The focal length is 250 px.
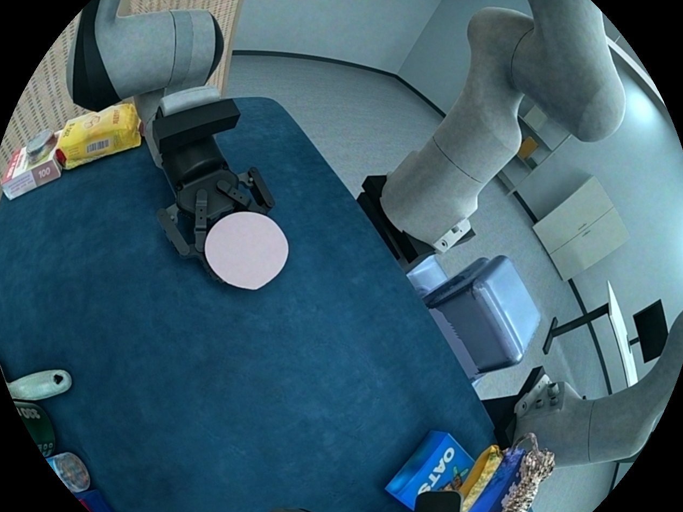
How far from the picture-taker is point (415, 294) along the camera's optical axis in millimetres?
361

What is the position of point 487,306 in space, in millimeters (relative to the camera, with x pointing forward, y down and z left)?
(387, 91, -265)

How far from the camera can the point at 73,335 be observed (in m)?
0.151

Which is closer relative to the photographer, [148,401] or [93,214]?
[148,401]

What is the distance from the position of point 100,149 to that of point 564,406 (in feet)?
2.884

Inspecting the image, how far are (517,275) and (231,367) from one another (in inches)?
22.74

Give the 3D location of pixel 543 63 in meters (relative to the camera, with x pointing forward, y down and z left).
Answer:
(0.133, -0.195, -0.205)

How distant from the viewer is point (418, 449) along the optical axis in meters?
0.234

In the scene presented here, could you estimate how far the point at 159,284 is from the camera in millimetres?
231

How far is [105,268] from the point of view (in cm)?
20.6

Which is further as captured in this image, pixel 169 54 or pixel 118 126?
pixel 118 126

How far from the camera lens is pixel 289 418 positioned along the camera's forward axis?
0.217 metres

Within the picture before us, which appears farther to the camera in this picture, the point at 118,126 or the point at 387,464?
the point at 118,126

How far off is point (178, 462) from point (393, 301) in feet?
1.106

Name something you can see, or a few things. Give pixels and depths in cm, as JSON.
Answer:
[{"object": "yellow food packet", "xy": [102, 126], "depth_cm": 22.9}, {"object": "coiled rope", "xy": [531, 457], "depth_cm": 15.1}, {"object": "blue snack box", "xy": [422, 470], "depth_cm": 19.3}]

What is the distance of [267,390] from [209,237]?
17.3cm

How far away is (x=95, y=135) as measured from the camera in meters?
0.226

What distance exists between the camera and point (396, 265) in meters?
0.376
